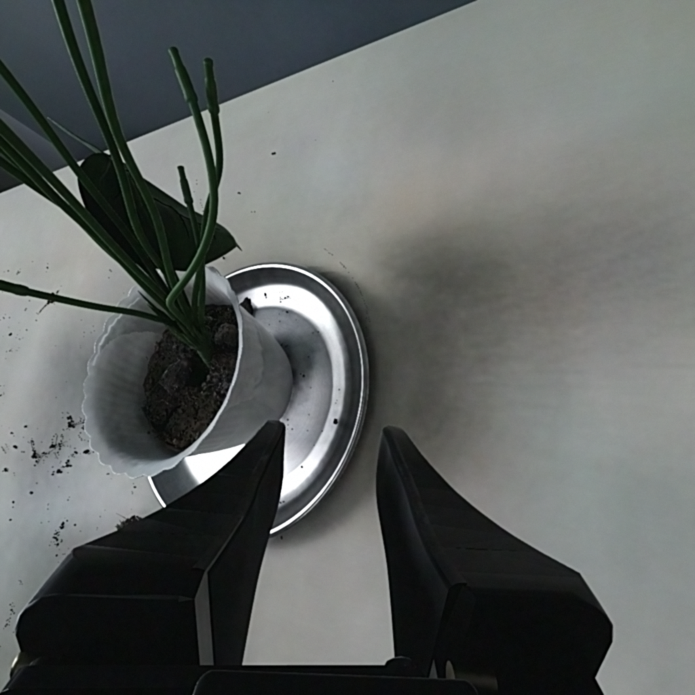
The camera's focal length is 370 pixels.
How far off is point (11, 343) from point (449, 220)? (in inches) 21.6 in
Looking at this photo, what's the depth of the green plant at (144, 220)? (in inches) 7.1 in
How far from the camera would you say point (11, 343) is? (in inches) 18.7 in
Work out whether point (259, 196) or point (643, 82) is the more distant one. point (259, 196)
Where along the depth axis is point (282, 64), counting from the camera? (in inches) 27.8 in
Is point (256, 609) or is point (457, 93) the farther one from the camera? point (457, 93)
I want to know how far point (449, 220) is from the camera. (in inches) 10.1 in
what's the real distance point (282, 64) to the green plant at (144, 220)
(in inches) 27.9 in
